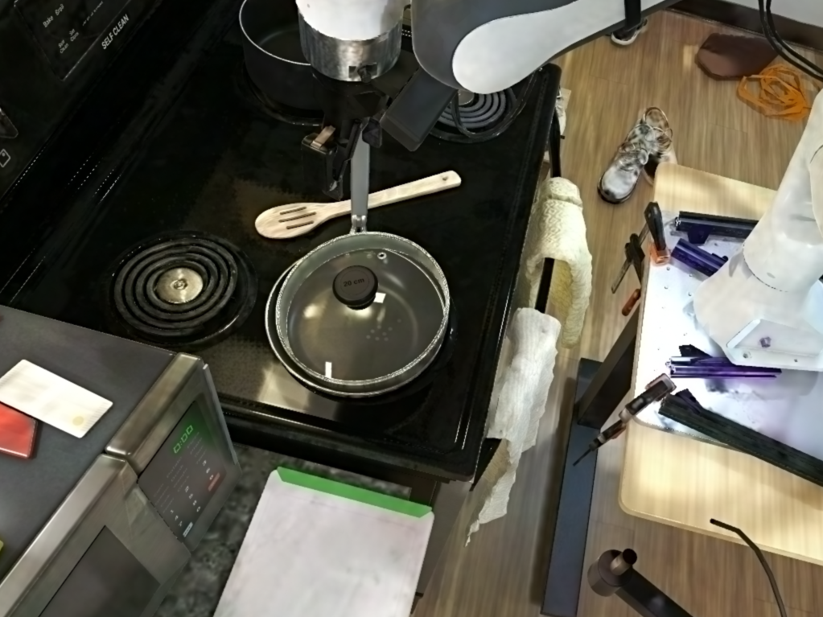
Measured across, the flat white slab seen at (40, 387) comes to 3.7 cm.
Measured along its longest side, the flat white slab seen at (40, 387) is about 8.7 cm.
